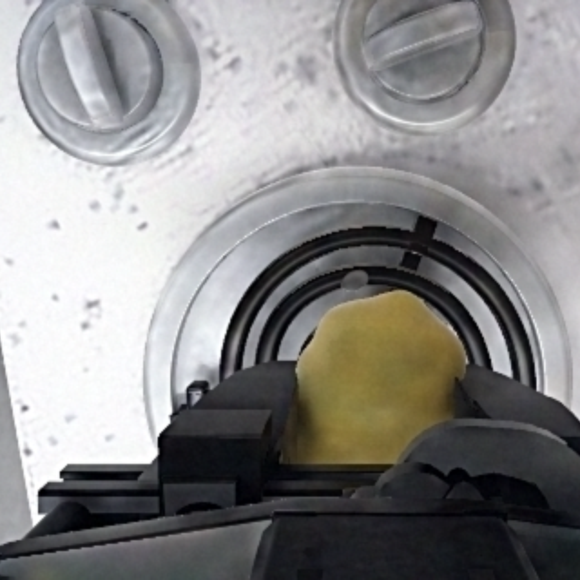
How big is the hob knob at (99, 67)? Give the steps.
Physical size ≈ 3.4 cm
Opposite edges: (72, 122), (125, 16)
Size in pixels = √((125 - 72)² + (122 - 16)²) = 119 px
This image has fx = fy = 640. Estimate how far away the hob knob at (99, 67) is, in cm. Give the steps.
Depth = focal length × physical size / size in pixels = 640 × 3.4 / 119 = 18.3 cm
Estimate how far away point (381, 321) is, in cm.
11.6
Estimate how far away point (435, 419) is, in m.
0.116
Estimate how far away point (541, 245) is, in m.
0.199
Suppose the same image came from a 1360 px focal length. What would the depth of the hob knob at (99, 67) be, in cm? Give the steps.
Depth = focal length × physical size / size in pixels = 1360 × 3.4 / 119 = 38.9 cm
